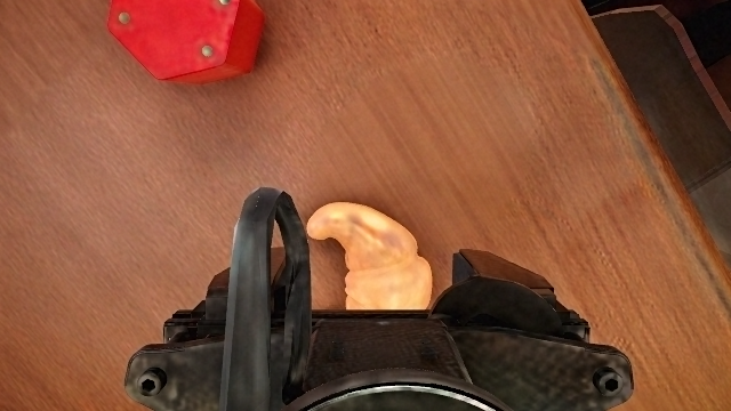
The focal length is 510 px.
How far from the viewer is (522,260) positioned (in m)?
0.21

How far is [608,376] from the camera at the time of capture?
0.327ft

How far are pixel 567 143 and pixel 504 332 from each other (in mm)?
127

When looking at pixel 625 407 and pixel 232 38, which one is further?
pixel 625 407

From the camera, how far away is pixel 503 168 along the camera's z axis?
8.16 inches

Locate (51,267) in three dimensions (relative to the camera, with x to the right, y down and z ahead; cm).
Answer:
(-13.3, 2.6, 21.6)

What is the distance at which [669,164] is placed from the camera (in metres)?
0.21

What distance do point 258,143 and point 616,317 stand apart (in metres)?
0.17

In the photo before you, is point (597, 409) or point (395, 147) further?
point (395, 147)

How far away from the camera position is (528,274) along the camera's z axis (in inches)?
5.12

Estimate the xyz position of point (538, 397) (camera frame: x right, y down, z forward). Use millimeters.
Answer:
(35, 39, 103)

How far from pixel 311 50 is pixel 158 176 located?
80mm

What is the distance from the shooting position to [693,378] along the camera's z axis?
8.87 inches

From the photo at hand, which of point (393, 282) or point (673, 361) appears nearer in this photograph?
point (393, 282)

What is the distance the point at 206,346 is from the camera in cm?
10.2

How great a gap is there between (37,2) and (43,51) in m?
0.02

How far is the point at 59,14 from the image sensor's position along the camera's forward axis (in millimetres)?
196
